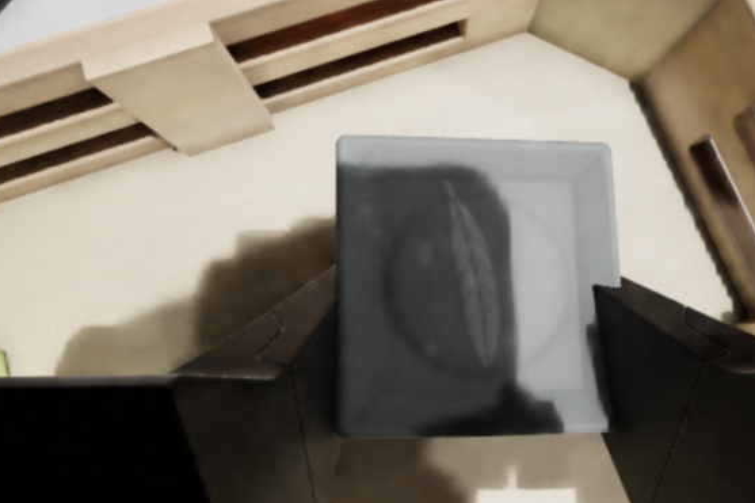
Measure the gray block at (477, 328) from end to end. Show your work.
Real size ≈ 5.5 cm
Edges: (477, 138), (477, 436)
Size in the image = 436 − 138 = 298 px
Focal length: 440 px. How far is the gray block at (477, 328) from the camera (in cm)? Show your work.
Depth = focal length × real size ÷ size in the image = 440 × 5.5 ÷ 298 = 8.1 cm
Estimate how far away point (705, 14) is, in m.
0.120
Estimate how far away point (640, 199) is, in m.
0.148
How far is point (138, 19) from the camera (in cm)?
10.4
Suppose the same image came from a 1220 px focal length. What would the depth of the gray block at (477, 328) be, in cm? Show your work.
Depth = focal length × real size ÷ size in the image = 1220 × 5.5 ÷ 298 = 22.5 cm
